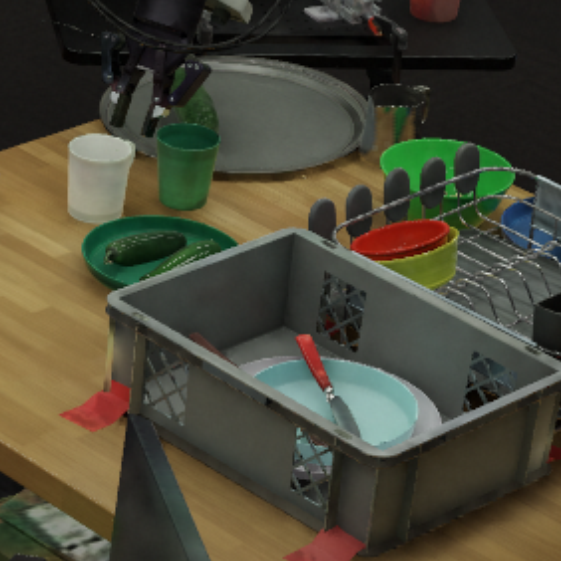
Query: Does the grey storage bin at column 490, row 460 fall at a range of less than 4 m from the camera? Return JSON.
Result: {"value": true}
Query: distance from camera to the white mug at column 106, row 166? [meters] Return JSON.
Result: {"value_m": 3.58}
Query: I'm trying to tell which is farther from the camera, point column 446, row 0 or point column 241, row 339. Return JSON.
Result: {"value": "point column 446, row 0"}
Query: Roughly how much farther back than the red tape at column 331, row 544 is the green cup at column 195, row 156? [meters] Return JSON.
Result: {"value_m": 0.58}
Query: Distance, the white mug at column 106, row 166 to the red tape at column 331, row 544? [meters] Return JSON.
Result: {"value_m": 0.70}
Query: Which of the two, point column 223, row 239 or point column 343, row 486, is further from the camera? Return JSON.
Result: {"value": "point column 223, row 239"}
